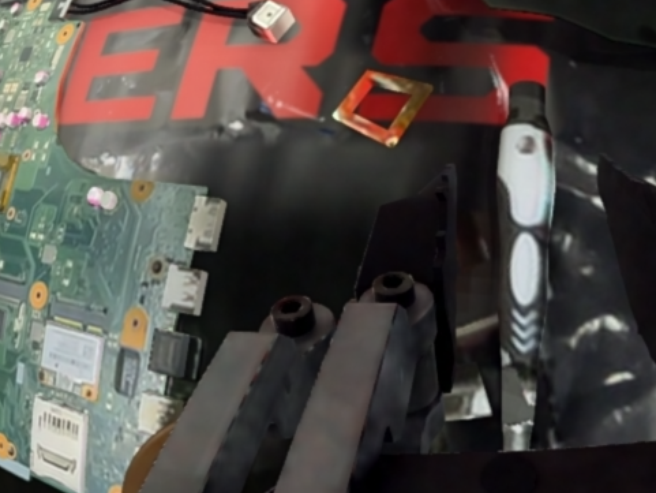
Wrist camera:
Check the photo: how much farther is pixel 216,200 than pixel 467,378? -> 3.2cm
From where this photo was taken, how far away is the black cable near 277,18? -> 18.3cm
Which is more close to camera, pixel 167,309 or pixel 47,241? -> pixel 167,309
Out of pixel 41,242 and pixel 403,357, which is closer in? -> pixel 403,357
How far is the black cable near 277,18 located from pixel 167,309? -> 10.2cm
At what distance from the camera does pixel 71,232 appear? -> 19.5cm
